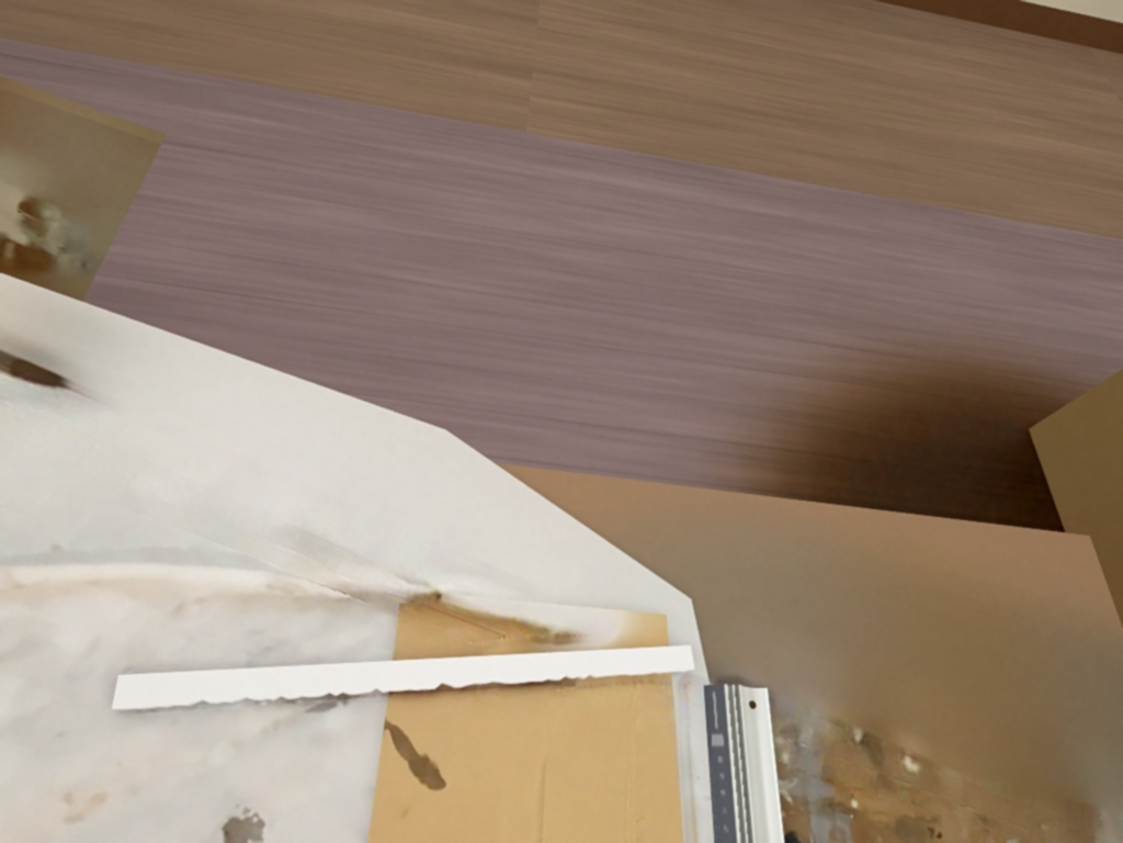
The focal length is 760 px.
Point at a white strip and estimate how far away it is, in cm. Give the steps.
Location: (639, 663)
Edges: (115, 692), (692, 656)
Size in the image = sqrt((692 - 115)^2 + (692 - 656)^2) = 578 px
Actual size ≈ 35.3 cm
Distance = focal length * actual size / size in the image = 760 * 35.3 / 578 = 46.4 cm
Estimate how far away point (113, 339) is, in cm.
56.6
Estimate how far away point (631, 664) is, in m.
0.502
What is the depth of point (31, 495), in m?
0.496
